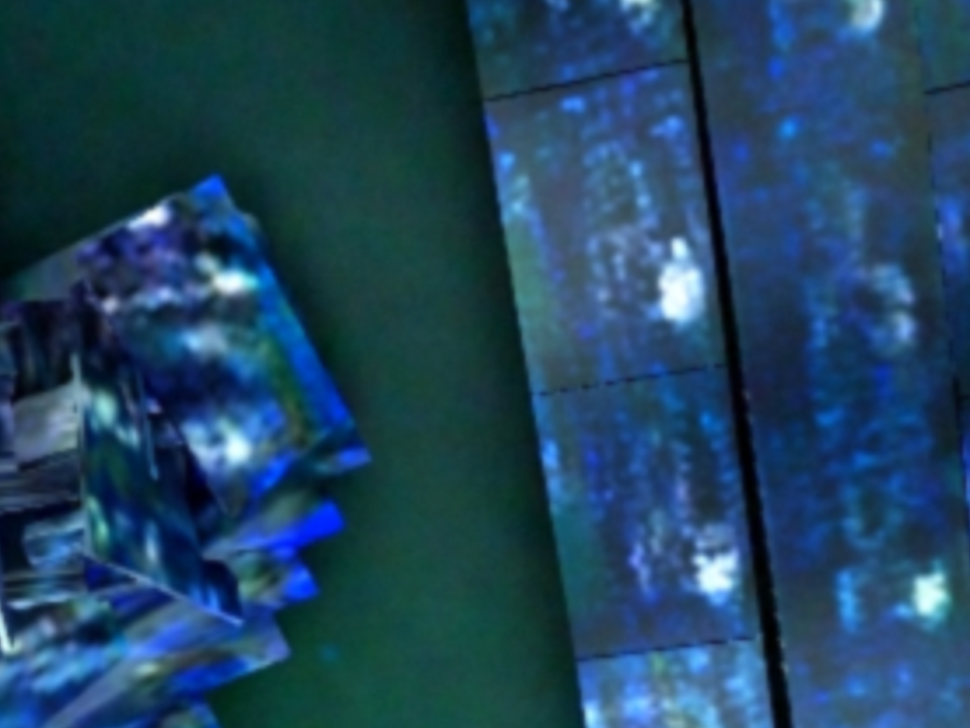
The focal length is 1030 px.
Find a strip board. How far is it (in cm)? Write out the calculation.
Pixel: (607, 264)
Opposite edges: (585, 80), (633, 377)
Size in pixels = √((633 − 585)² + (377 − 80)²) = 301 px
Real size ≈ 4.0 cm
Depth = focal length × real size ÷ size in pixels = 1030 × 4.0 ÷ 301 = 13.7 cm
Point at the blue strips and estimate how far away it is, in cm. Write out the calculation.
Pixel: (849, 351)
Opposite edges: (756, 459), (958, 438)
Size in pixels = √((958 − 756)² + (459 − 438)²) = 203 px
Real size ≈ 2.7 cm
Depth = focal length × real size ÷ size in pixels = 1030 × 2.7 ÷ 203 = 13.7 cm
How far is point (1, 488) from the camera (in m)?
0.132
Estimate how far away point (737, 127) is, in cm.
13.6
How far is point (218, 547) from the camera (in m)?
0.148
